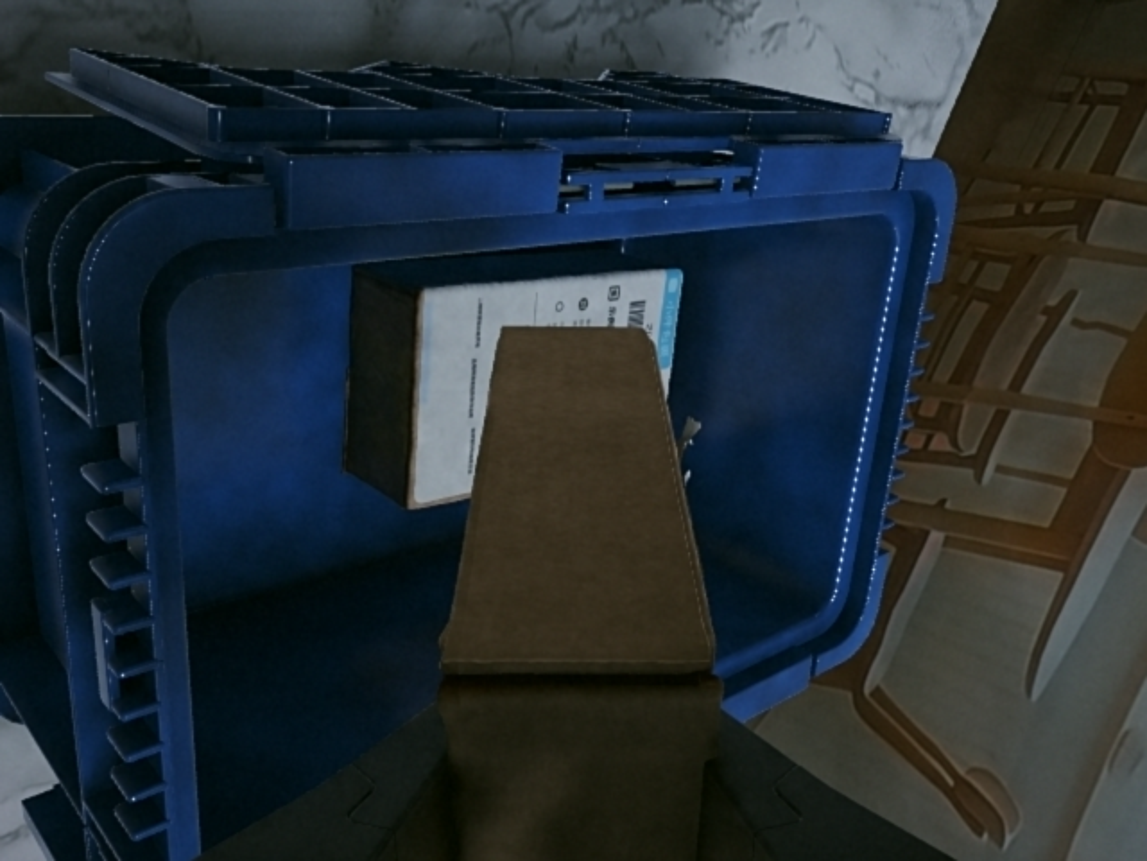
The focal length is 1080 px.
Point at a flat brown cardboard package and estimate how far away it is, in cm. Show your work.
Position in the image: (565, 738)
Endpoints: (455, 593), (705, 593)
Span in pixels = 705 - 455 = 250 px
Actual span ≈ 3.1 cm
Depth = focal length · actual span / span in pixels = 1080 · 3.1 / 250 = 13.4 cm
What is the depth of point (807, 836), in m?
0.106
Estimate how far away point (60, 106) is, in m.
0.317
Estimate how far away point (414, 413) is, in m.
0.372
